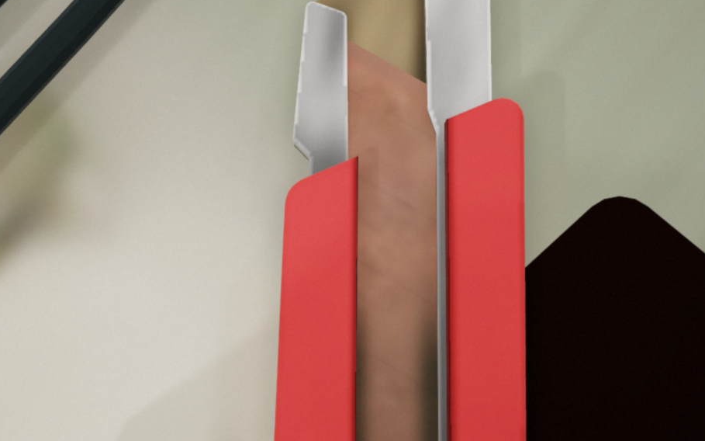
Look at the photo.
> Camera distance of the spot at pixel <495, 179>?
Options: 8.3 cm | 11.7 cm | 16.6 cm | 5.9 cm
11.7 cm
> Taking depth into account, what's the distance between the spot at pixel <456, 297> and the spot at pixel <495, 179>? Use cm.
1.4 cm
> Please tell me the depth of the spot at pixel <413, 401> as seen from the camera.
Options: 5.9 cm | 22.6 cm | 11.6 cm
11.6 cm
> Depth reading at the spot at pixel <405, 251>?
Options: 52.0 cm | 108.6 cm | 24.9 cm | 11.9 cm
11.9 cm
> From the camera, how far is the spot at pixel <331, 174>?
Options: 11.7 cm | 5.3 cm | 25.7 cm | 2.4 cm
11.7 cm
> Can you tell how far the spot at pixel <290, 238> is from the camera?
Options: 55.6 cm | 11.5 cm | 25.3 cm
11.5 cm
